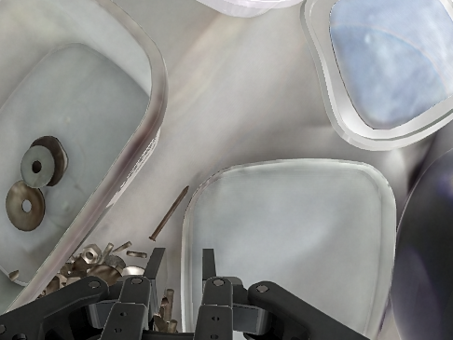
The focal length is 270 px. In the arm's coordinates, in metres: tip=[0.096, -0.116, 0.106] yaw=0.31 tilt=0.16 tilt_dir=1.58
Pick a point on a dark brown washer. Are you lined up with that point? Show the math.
Dark brown washer: pixel (61, 162)
Going straight down, the gripper lands at: (184, 259)
Offset right in the image ≈ -0.079 m
Offset up in the image ≈ 0.059 m
Image right, in the arm's axes = (cos(yaw), sin(yaw)) = (cos(0.31), sin(0.31)) = (0.952, 0.305)
Image up, in the arm's axes = (-sin(yaw), cos(yaw)) = (-0.305, 0.952)
Move = offset right × image right + offset up × image up = -0.079 × (0.952, 0.305) + 0.059 × (-0.305, 0.952) = (-0.093, 0.032) m
Goal = tip + move = (0.096, -0.116) + (-0.093, 0.032) = (0.003, -0.084) m
Length of the move = √((-0.093)² + 0.032²) = 0.098 m
Lined up (within 0.02 m)? 0.098 ≥ 0.02, so no
